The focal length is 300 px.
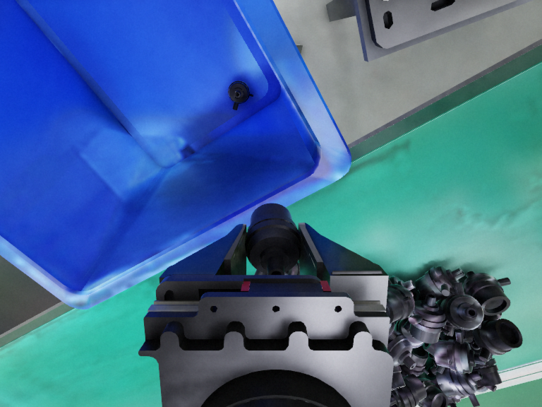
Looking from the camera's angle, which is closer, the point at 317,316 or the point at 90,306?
the point at 317,316

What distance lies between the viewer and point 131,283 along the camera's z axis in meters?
0.32

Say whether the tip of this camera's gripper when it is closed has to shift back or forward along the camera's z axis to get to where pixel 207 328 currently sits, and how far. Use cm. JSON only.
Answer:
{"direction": "back", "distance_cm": 9.5}

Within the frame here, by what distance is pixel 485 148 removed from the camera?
0.26 metres

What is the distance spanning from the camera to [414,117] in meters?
0.27

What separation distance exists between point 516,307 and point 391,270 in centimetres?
17.0

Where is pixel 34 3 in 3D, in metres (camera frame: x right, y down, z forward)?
(-0.348, -0.293, 0.438)

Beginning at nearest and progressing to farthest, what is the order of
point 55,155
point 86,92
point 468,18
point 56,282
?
point 468,18, point 56,282, point 55,155, point 86,92

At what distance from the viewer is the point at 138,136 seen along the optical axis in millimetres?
535

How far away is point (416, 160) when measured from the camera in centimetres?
26.9

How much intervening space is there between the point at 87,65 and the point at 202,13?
20.7 cm

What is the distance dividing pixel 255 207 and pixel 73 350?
366 millimetres

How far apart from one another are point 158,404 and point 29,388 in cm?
20.1

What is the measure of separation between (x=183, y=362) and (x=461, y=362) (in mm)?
341

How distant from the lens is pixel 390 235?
1.018ft

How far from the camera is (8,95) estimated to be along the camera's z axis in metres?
0.37

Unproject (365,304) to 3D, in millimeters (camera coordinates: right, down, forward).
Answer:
(33, 35, 103)

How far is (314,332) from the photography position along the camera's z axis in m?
0.10

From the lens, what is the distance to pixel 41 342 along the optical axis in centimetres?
41.3

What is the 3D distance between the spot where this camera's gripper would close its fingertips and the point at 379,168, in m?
0.14

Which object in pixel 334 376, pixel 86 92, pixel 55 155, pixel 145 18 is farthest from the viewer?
pixel 86 92

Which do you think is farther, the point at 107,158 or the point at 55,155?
the point at 107,158

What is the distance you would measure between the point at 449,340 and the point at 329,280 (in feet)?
1.02

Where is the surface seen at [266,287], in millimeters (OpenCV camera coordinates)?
(-2, 29, 105)

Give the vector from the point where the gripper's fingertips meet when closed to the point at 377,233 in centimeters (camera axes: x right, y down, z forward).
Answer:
(10.9, 0.6, 11.7)

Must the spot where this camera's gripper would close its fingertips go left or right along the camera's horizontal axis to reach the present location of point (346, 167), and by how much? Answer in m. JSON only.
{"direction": "right", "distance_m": 0.061}
